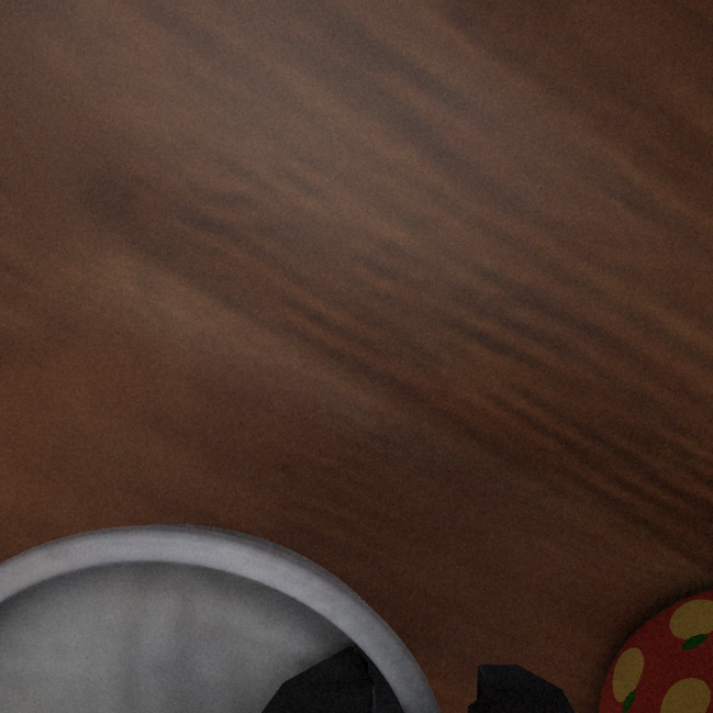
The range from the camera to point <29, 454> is 18 centimeters.
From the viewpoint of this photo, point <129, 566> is 10 centimeters away.
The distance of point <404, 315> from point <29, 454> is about 9 centimeters.
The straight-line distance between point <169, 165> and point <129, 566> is 9 centimeters.
